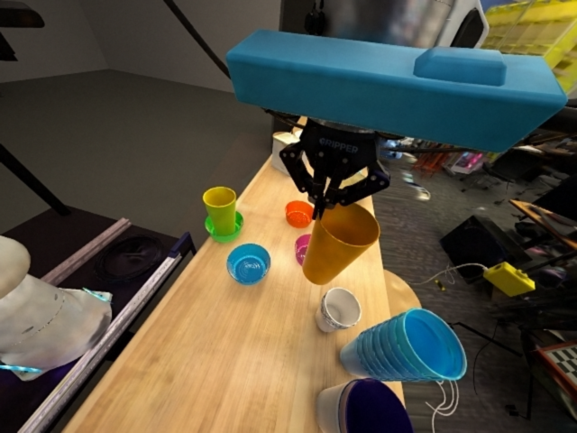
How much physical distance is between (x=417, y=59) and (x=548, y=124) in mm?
57

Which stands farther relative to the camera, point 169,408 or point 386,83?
point 169,408

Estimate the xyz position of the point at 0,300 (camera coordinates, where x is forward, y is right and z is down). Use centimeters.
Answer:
(27.4, -45.9, 13.4)

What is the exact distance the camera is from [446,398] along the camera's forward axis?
1.113 meters

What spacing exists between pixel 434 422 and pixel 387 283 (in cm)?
94.7

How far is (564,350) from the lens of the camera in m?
0.986

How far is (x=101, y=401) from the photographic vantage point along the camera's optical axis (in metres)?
0.303

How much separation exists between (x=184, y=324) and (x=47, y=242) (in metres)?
0.619

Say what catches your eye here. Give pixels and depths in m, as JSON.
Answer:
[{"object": "yellow-green tumbler", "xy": [224, 215], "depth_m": 0.487}, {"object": "orange bowl", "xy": [300, 210], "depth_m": 0.718}, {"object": "blue bowl", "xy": [251, 258], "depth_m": 0.537}, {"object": "yellow tumbler", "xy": [213, 195], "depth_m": 0.517}, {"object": "light blue cup", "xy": [422, 343], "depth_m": 0.266}, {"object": "orange tumbler", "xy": [334, 252], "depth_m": 0.228}]

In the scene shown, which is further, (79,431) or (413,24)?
(79,431)

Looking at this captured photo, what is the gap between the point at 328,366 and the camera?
15.22 inches

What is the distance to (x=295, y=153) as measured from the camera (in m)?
0.195

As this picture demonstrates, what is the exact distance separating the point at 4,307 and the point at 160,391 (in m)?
0.285

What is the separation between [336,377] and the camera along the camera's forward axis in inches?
14.81

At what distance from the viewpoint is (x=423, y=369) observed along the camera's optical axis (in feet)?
0.679

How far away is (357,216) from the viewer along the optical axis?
275 mm

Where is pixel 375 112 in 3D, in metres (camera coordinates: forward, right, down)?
(0.078, 0.039, -0.047)

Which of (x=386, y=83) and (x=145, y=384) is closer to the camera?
(x=386, y=83)
